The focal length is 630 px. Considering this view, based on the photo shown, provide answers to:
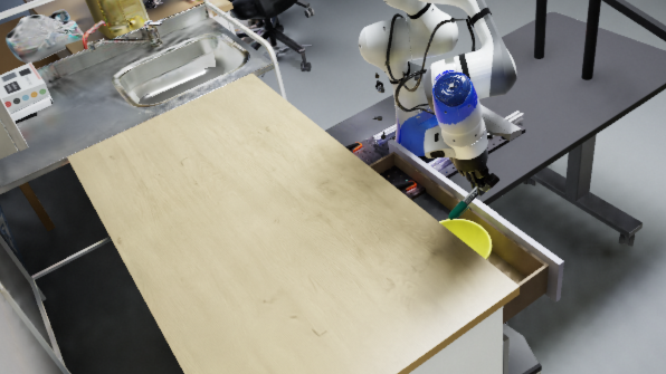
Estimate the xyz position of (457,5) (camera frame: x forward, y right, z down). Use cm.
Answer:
(126.3, 25.3, -37.0)

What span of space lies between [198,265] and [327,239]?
0.312m

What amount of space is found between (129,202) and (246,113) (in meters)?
0.461

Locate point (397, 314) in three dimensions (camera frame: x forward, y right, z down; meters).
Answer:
(1.290, 0.132, 0.261)

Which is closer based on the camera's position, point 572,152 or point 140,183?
point 140,183

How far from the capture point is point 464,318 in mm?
1254

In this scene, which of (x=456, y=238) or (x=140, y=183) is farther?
(x=140, y=183)

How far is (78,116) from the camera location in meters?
2.130

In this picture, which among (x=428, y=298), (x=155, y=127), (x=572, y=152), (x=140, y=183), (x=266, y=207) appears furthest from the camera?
(x=572, y=152)

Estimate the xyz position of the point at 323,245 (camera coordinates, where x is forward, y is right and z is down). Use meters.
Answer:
(1.475, -0.022, 0.136)

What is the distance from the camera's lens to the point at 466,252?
1.382 metres

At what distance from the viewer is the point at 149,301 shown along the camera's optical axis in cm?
143.4

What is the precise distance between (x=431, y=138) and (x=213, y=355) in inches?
24.83

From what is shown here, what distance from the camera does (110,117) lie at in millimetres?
2091

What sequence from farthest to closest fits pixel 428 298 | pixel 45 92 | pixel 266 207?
1. pixel 45 92
2. pixel 266 207
3. pixel 428 298

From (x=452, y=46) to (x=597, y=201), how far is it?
4.017 feet

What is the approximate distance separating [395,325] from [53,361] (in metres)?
1.592

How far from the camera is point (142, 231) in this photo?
5.318 ft

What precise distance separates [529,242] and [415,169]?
40.7cm

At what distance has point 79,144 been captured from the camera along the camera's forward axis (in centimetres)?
199.7

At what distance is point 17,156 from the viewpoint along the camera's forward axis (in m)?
2.003

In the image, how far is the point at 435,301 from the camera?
1.297 metres

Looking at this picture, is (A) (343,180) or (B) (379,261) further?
(A) (343,180)
